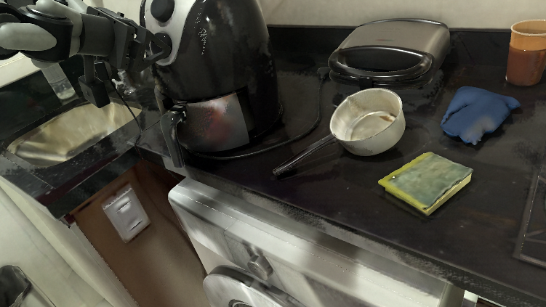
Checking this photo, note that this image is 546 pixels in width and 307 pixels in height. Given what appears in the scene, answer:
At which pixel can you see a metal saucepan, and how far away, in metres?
(378, 125), 0.660 metres

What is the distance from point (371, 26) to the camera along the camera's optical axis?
33.98 inches

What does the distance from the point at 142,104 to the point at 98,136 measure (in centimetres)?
35.7

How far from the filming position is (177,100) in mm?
698

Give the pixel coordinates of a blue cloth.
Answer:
(467, 120)

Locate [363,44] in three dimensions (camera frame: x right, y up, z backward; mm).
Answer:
(204, 247, -796)

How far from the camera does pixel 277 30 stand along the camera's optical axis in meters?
1.110

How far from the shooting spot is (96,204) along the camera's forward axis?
795 millimetres

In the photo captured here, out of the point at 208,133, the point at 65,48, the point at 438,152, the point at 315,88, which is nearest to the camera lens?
the point at 65,48

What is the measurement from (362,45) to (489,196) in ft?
1.422

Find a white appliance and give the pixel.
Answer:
[210, 222]

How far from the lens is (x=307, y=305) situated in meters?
0.664

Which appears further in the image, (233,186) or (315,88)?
(315,88)

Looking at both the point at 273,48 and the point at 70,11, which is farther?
the point at 273,48

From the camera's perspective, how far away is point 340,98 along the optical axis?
2.697 ft

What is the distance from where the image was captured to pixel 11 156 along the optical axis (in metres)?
0.957

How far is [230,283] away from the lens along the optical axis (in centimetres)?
75.5

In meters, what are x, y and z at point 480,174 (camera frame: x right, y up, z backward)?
(0.322, -0.033, -0.547)

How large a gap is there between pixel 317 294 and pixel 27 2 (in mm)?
758

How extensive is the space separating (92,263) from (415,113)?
848 millimetres
